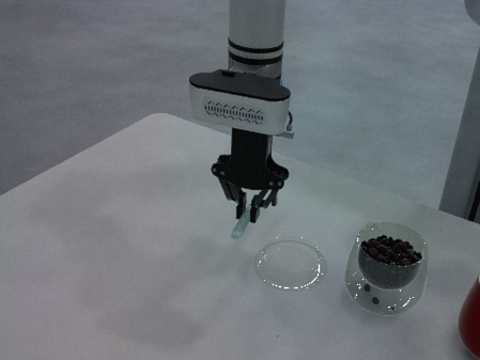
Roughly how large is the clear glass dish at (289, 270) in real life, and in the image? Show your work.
Actual span ≈ 9.1 cm
Edge pixels: (253, 263), (327, 263)
Apparent span = 327 − 253 = 74 px
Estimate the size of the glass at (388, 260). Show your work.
Actual span ≈ 11.0 cm
Edge pixels: (376, 313), (398, 224)
Apparent span = √((398 − 376)² + (313 − 224)²) = 92 px
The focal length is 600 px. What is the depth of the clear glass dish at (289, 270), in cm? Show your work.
Depth = focal length × actual span / apparent span = 600 × 9.1 / 74 = 73.8 cm
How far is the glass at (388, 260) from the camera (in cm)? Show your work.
Depth = focal length × actual span / apparent span = 600 × 11.0 / 92 = 71.7 cm
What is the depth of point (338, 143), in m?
2.56
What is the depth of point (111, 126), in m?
2.48
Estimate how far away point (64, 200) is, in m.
0.82
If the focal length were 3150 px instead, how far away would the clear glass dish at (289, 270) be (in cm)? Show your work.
Depth = focal length × actual span / apparent span = 3150 × 9.1 / 74 = 387.4 cm
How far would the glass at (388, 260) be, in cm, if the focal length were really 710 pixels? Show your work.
Depth = focal length × actual span / apparent span = 710 × 11.0 / 92 = 84.9 cm
